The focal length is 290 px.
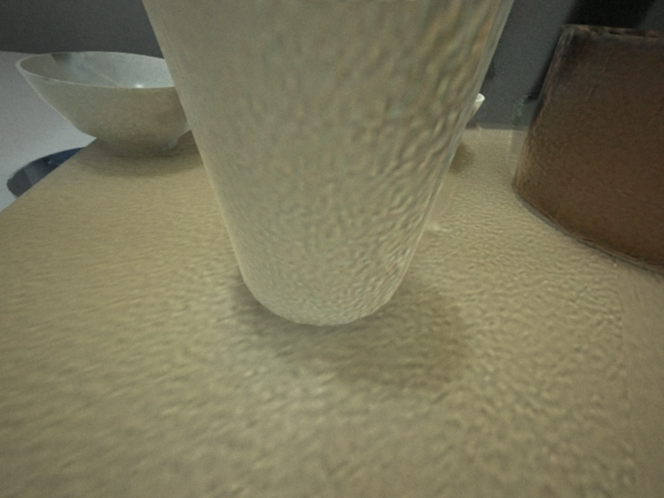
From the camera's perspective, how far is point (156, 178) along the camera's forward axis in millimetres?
184

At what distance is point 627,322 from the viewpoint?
130 millimetres

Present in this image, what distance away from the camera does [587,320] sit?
12.8 cm

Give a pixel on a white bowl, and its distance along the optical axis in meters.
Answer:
(138,97), 0.166 meters

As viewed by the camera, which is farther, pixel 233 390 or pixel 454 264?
pixel 454 264

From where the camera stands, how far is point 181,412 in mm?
81

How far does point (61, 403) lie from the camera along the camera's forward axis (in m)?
0.079

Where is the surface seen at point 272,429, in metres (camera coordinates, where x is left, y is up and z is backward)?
(0.017, -0.050, -0.080)

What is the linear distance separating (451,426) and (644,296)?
136mm

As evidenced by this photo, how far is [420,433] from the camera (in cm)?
8.4

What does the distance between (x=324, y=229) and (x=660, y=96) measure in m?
0.173

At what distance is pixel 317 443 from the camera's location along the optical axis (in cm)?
7.9

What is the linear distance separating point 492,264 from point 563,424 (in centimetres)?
7.8

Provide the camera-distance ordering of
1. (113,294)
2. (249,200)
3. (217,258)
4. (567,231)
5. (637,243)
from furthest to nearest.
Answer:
(567,231) > (637,243) > (217,258) > (113,294) > (249,200)

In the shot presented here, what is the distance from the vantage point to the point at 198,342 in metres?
0.098

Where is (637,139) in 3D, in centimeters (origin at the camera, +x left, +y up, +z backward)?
(-14.6, 5.2, -14.2)

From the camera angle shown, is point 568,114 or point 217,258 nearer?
point 217,258

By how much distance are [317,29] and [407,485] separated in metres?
0.098
